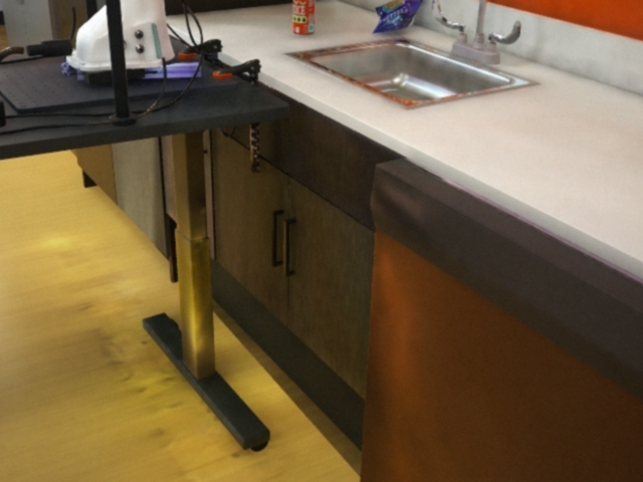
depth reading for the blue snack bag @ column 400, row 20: 2.12 meters
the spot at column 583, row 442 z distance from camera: 1.13 meters
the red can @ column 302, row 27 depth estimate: 2.08 meters
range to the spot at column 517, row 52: 1.95 meters
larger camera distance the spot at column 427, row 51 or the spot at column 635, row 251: The spot at column 427, row 51
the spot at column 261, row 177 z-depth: 1.90 meters
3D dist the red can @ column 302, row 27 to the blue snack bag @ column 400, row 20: 0.26 meters
